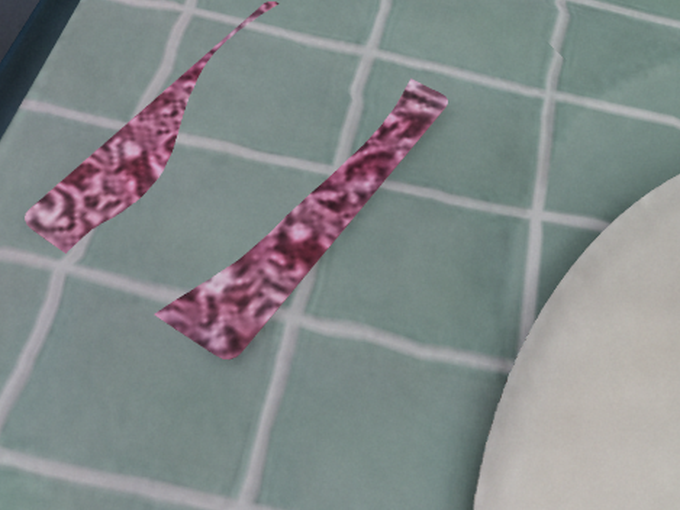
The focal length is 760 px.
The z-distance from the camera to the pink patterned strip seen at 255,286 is 156 millimetres.
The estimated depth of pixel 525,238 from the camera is 168 millimetres.
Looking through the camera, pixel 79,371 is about 145 millimetres away.
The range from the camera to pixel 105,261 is 157 millimetres.
